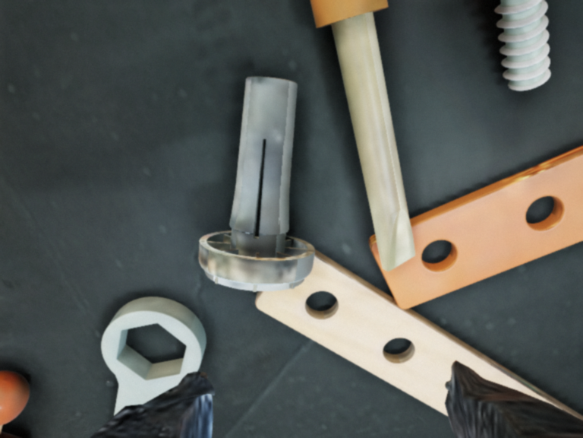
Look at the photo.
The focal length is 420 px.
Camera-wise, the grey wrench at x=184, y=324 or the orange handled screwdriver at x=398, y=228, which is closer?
Of the grey wrench at x=184, y=324 and the orange handled screwdriver at x=398, y=228, the camera is closer to the orange handled screwdriver.

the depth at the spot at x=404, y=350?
In this image, the depth of the spot at x=404, y=350 is roughly 170 millimeters.

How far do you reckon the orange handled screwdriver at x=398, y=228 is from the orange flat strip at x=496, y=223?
The estimated distance from the orange flat strip at x=496, y=223 to the orange handled screwdriver at x=398, y=228 is 36 millimeters.

